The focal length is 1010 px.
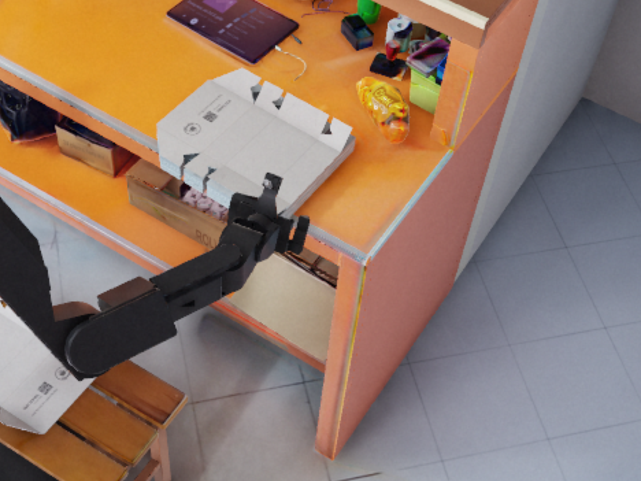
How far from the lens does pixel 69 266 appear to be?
9.567ft

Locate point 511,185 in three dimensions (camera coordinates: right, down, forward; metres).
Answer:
(0.583, -0.167, 3.060)

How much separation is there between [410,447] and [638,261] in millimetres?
990

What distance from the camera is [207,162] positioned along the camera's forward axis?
6.470 ft

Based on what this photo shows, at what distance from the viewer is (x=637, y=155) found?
3.36 metres

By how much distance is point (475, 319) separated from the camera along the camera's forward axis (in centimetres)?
290.1

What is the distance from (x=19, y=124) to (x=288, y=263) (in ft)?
3.14

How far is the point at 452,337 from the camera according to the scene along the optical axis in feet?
9.38

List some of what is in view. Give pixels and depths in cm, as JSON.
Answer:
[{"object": "wooden bench", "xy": [104, 450], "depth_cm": 211.4}, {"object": "black tablet", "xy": [228, 26], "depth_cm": 227.1}]

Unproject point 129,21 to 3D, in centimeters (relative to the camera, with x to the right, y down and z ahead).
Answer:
(-42.9, -49.2, 227.1)

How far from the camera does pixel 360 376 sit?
2382mm

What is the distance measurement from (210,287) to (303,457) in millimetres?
1116

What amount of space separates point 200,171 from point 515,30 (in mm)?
715

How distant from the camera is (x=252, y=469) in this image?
2.57m

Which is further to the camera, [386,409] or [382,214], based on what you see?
[386,409]

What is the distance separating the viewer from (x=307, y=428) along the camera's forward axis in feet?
8.70

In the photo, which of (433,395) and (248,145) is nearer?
(248,145)

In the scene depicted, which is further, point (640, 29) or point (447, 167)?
point (640, 29)
